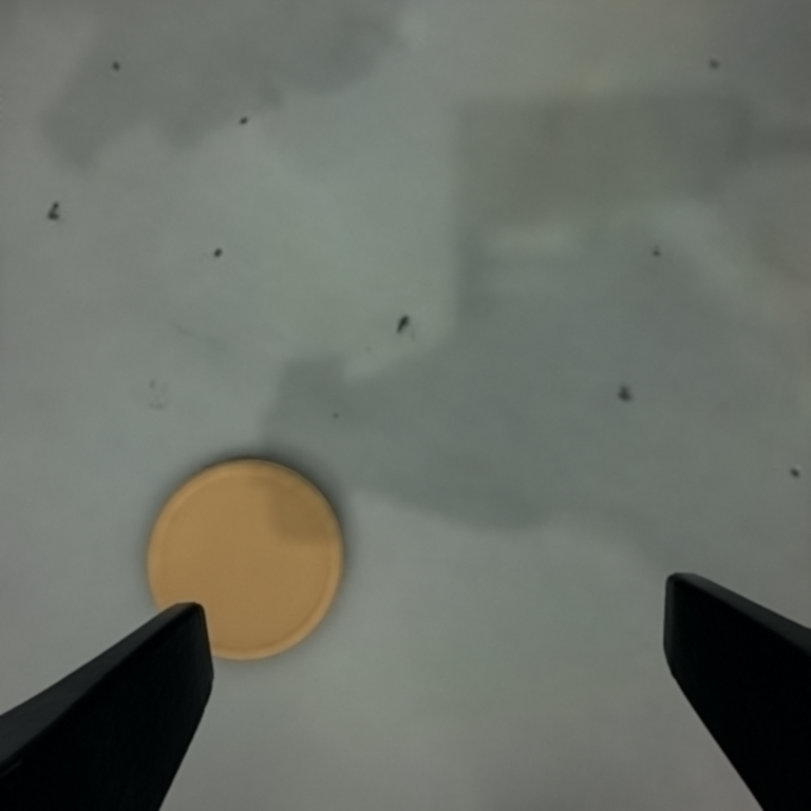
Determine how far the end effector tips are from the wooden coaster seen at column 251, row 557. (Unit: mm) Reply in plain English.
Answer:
The wooden coaster seen at column 251, row 557 is located 102 millimetres from the end effector's fingertips.
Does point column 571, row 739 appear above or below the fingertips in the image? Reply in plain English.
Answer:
In the image, point column 571, row 739 is below the fingertips.
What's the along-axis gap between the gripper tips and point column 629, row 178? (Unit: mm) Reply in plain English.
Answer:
The approach-axis offset between the TCP and point column 629, row 178 is 119 millimetres.
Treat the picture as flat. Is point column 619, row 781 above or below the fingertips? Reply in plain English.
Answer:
In the picture, point column 619, row 781 is below the fingertips.
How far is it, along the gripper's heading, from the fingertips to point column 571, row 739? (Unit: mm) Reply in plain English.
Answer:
The gripper's remaining advance to be level with point column 571, row 739 is 61 millimetres.
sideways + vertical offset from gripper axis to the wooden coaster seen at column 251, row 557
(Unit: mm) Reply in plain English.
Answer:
The in-plane displacement from the gripper axis to the wooden coaster seen at column 251, row 557 amounts to 64 millimetres left and 26 millimetres down.
